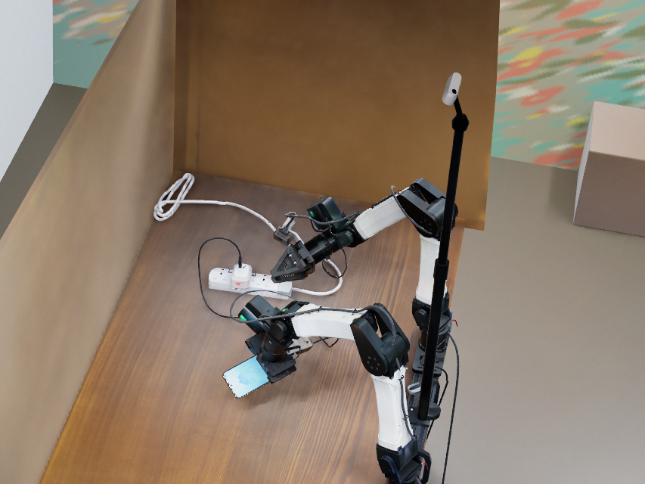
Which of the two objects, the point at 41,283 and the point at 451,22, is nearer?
the point at 41,283

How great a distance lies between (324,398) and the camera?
13.935 ft

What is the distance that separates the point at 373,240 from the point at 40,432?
3.863 feet

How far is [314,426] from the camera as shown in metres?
4.172

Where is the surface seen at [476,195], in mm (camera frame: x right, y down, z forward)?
(404, -122, 4788)

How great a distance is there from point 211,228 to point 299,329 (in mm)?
891

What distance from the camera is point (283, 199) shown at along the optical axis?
15.863 feet

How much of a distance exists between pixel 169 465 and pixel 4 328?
684 mm

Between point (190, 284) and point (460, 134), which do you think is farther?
point (190, 284)

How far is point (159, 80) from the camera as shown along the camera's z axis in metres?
4.547

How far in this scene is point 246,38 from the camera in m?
4.621

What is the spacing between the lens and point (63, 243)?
3846mm

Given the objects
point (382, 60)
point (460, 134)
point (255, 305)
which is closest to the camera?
point (460, 134)

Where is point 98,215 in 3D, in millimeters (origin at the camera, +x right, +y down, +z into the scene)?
(-507, -61, 4126)

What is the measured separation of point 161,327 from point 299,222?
0.558 m

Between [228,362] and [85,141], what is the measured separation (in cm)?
71.0

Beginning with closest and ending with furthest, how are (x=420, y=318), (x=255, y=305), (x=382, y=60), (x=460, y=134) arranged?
(x=460, y=134) → (x=255, y=305) → (x=420, y=318) → (x=382, y=60)

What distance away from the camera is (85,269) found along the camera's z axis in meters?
4.080

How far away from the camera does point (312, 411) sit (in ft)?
13.807

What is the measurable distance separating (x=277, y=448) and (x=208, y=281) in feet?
1.959

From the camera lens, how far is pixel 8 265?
11.347ft

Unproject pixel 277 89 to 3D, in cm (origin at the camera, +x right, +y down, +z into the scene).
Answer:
(-11.7, -39.2, 469.5)
